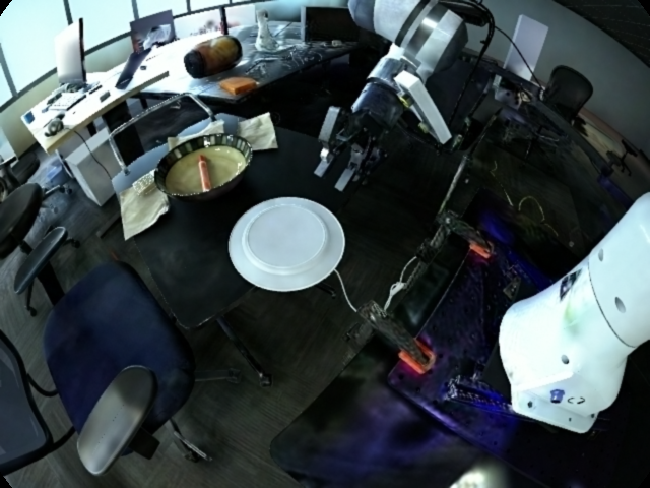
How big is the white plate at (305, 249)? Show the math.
True span ~ 18.9 cm
Edges: (228, 244), (345, 244)
Apparent span = 345 - 228 = 117 px
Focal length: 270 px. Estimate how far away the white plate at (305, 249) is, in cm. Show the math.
Depth = focal length * true span / apparent span = 270 * 18.9 / 117 = 43.6 cm
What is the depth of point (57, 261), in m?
1.14
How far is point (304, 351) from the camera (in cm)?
101.7
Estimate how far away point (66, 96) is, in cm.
96.3
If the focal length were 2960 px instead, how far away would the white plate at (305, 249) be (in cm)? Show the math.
Depth = focal length * true span / apparent span = 2960 * 18.9 / 117 = 478.2 cm
